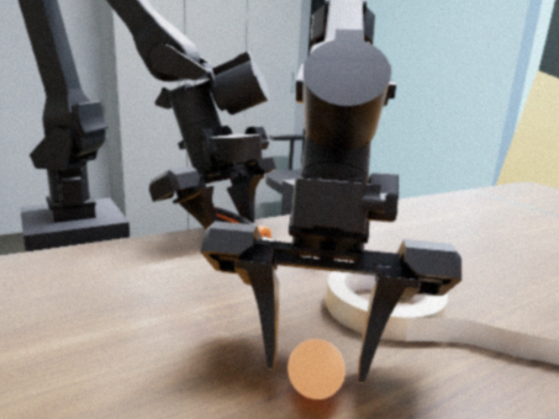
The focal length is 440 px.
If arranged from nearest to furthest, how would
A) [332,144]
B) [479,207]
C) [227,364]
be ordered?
[332,144], [227,364], [479,207]

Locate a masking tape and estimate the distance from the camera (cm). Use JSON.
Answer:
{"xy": [418, 323], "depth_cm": 38.5}

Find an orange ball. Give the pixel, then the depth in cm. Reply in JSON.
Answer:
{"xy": [309, 364], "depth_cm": 29.8}

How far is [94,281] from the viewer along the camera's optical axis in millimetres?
465

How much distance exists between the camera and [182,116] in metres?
0.576

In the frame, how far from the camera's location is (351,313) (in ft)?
1.312

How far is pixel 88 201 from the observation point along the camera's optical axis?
655 mm

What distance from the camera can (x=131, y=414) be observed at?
0.954 ft

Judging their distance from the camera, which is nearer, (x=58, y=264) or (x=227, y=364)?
(x=227, y=364)

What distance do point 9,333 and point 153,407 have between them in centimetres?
16.5

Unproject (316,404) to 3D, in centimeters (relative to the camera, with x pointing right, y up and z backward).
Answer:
(2.6, -13.9, -30.9)

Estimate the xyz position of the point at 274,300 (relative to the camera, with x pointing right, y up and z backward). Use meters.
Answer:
(-0.004, -0.066, -0.319)

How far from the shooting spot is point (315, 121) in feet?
1.001

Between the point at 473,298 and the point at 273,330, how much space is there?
0.871ft

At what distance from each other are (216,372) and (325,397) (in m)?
0.087

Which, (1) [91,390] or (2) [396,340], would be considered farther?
(2) [396,340]

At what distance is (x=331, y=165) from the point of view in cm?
34.1

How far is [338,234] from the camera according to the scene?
318 mm

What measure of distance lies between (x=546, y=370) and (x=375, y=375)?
14.4cm
